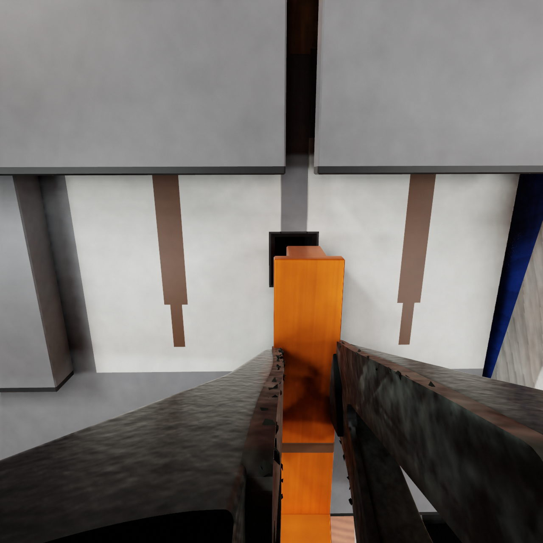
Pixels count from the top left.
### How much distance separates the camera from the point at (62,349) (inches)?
3.4

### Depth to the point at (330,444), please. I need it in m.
0.079

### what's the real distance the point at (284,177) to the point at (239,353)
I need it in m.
0.047

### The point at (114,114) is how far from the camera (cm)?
6.1

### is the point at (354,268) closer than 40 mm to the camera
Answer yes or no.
no

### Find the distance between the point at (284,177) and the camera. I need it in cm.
8.0

